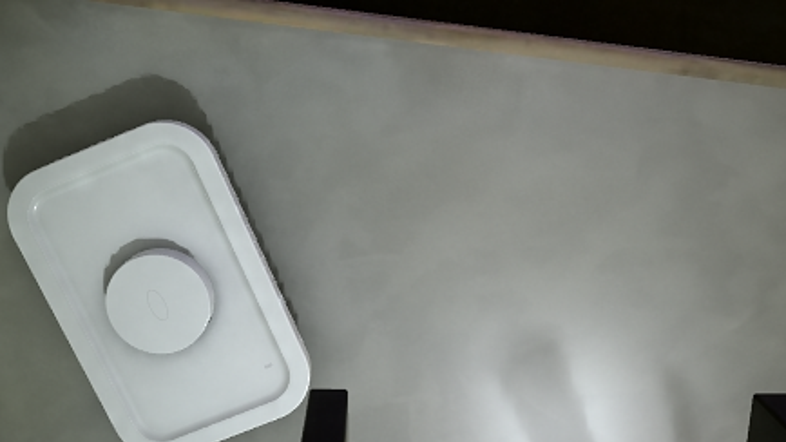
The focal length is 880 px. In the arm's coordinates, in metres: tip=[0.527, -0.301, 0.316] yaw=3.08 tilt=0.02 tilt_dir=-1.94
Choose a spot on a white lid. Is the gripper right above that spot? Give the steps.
White lid: at (223, 350)
Spot straight below the gripper: (440, 177)
Error right in the image ≈ -0.108 m
Error up in the image ≈ -0.084 m
Image right, in the arm's axes = (cos(yaw), sin(yaw)) = (cos(3.08), sin(3.08)) = (-0.998, 0.062)
Image up, in the arm's axes = (-sin(yaw), cos(yaw)) = (-0.062, -0.998)
Move = error right · image right + error up · image up = -0.108 · (-0.998, 0.062) + (-0.084) · (-0.062, -0.998) = (0.113, 0.077) m
New position = tip + move = (0.527, -0.301) + (0.113, 0.077) = (0.640, -0.224) m
Length of the move = √(0.113² + 0.077²) = 0.137 m
Lined up (within 0.02 m)? 0.137 ≥ 0.02, so no
